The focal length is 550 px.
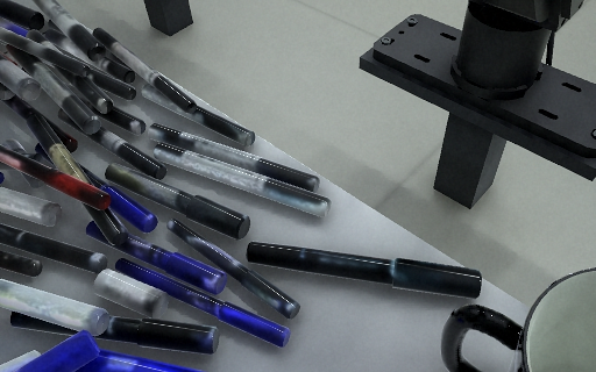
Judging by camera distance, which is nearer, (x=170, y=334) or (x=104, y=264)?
(x=170, y=334)

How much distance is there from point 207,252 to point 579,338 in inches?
8.24

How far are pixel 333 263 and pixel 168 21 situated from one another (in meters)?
0.520

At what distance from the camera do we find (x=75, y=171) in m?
0.370

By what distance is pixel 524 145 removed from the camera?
0.413 metres

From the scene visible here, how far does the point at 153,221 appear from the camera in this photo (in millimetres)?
360

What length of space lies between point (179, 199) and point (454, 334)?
7.79 inches

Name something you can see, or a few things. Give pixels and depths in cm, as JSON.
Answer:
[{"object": "pen", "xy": [417, 273], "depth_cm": 31.5}]

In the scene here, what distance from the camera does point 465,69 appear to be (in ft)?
1.387

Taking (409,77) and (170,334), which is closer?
(170,334)

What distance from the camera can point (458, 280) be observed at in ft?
1.021

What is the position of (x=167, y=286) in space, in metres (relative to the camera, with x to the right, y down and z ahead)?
(-0.078, 0.060, 0.326)

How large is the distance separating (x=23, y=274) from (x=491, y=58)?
1.150 ft

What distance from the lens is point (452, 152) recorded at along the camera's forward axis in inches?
19.64

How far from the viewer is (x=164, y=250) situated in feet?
1.115

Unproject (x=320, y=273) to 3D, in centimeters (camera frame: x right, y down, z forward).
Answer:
(1.4, 5.3, 33.1)

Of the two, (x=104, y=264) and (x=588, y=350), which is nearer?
(x=588, y=350)

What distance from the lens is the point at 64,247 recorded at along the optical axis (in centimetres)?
34.6
